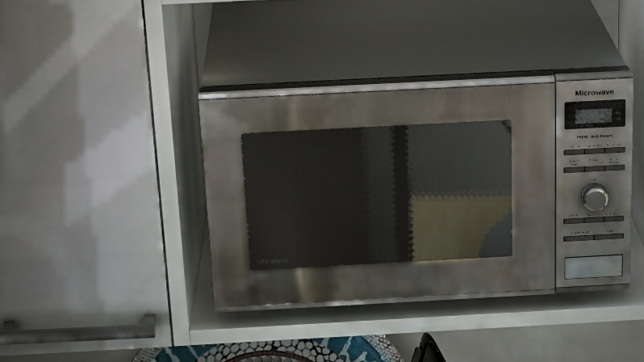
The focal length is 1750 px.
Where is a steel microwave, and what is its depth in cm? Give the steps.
Position in the image: (431, 94)
Edge pixels: (202, 158), (632, 135)
Apparent size = sqrt((632 - 202)**2 + (158 - 135)**2) = 431 px
Real size ~ 47.4 cm
Distance = focal length * real size / apparent size = 1750 * 47.4 / 431 = 192.5 cm
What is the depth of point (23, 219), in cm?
192.0
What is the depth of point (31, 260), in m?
1.938
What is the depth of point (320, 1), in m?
2.204
